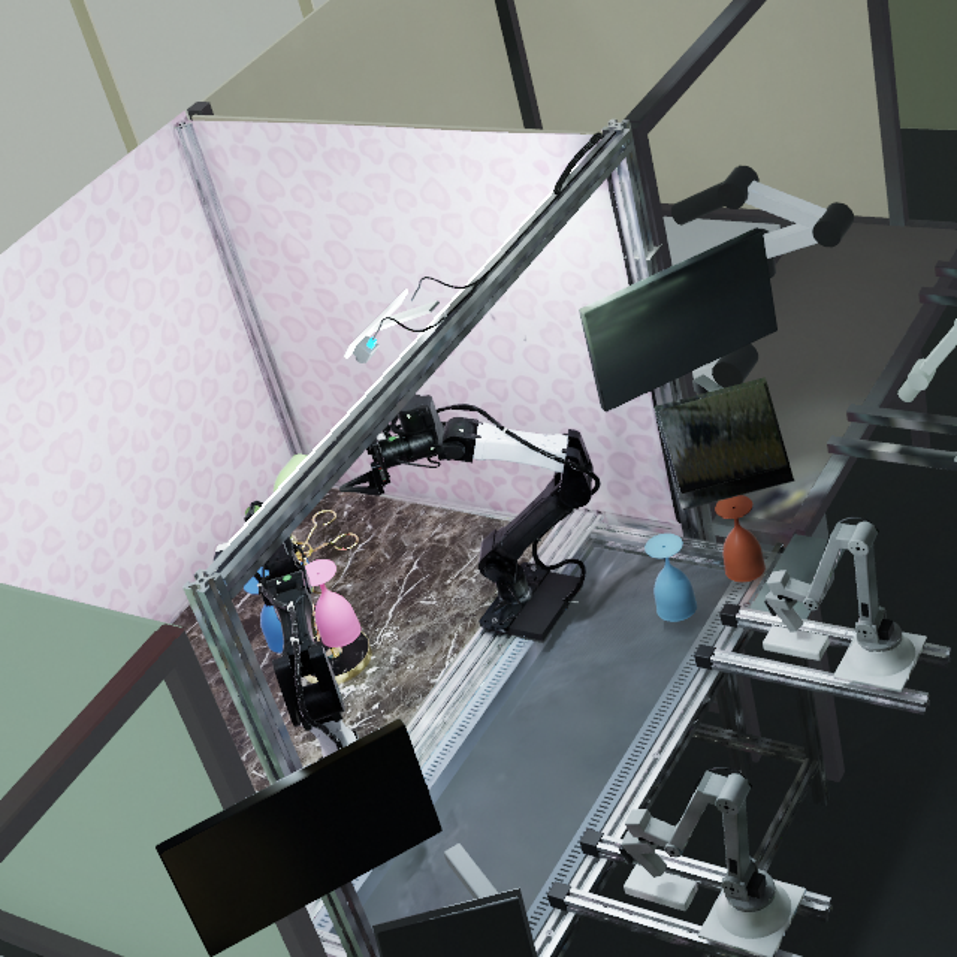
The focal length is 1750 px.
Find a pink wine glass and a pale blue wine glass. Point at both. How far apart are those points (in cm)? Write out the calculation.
Pink wine glass: pixel (335, 619), depth ≈ 344.8 cm
Pale blue wine glass: pixel (673, 583), depth ≈ 348.6 cm
Gap across the image ≈ 67.2 cm
Depth gap = 348.6 - 344.8 = 3.8 cm
Total distance = √(gap across the image² + depth gap²) = √(67.2² + 3.8²) = 67.3 cm
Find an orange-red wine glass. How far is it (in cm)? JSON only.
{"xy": [739, 546], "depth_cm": 353.4}
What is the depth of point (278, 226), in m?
3.83
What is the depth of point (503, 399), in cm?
382.0
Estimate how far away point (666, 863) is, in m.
2.91
